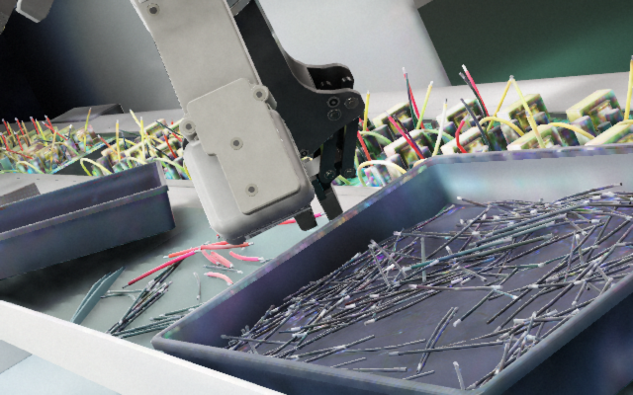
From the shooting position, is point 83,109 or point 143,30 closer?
point 83,109

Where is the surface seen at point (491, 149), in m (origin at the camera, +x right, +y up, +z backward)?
(0.097, 0.027, -0.809)

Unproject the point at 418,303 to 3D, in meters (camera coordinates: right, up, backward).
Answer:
(0.041, -0.042, -0.580)

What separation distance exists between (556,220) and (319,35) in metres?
1.205

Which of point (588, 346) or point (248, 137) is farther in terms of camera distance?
point (248, 137)

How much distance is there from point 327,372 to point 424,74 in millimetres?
1373

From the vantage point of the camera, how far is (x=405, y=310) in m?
0.579

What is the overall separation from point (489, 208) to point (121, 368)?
0.580 ft

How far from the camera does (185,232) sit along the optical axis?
3.000 ft

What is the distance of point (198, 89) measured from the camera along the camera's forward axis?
57.3 centimetres

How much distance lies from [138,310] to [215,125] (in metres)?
0.239

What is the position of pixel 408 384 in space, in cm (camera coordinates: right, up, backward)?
(2.8, -5.7, -44.6)

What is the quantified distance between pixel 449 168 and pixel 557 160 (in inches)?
3.08

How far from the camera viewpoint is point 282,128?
566mm

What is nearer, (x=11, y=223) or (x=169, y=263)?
(x=169, y=263)

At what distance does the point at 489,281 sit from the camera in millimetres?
566

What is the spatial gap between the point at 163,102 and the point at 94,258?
68.64 inches

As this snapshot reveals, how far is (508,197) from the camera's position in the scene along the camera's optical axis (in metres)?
0.648

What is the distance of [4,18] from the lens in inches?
37.27

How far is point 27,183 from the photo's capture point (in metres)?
1.476

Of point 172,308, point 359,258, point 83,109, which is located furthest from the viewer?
point 83,109

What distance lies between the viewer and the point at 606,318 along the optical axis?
44.3cm

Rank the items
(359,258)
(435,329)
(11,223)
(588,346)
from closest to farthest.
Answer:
(588,346)
(435,329)
(359,258)
(11,223)
